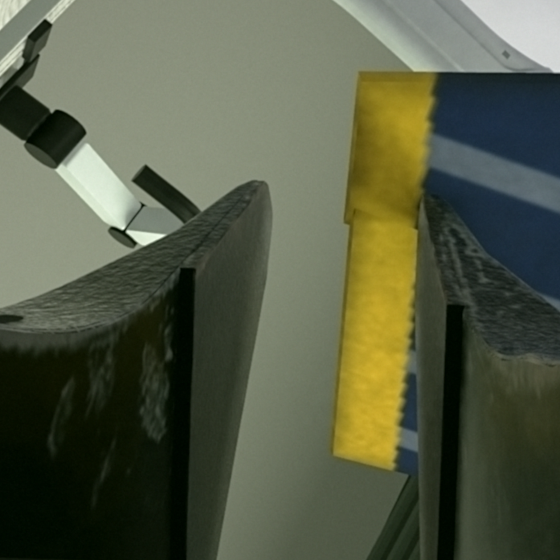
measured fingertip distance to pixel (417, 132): 17 mm
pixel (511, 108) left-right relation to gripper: right
